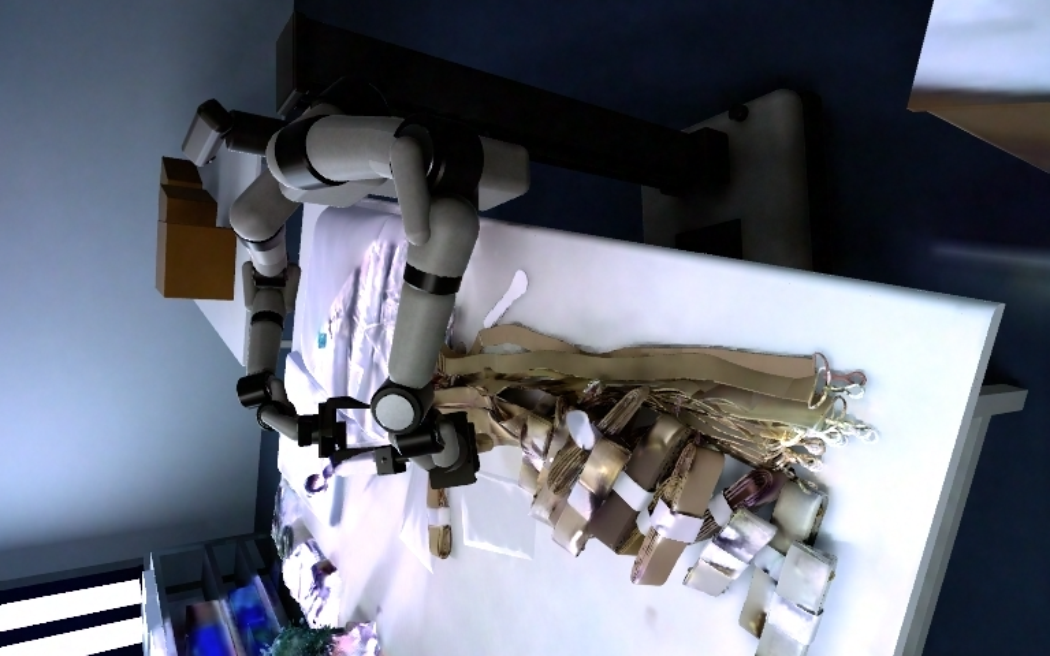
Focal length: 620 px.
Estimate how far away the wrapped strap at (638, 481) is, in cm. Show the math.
True size ~ 19.7 cm
Endpoints: (602, 542), (677, 418)
Size in pixels = sqrt((677 - 602)**2 + (542 - 418)**2) = 145 px
Distance = focal length * true size / size in pixels = 620 * 19.7 / 145 = 84.2 cm
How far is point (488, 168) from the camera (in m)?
1.09
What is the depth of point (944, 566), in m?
1.14
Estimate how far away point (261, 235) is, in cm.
107.5
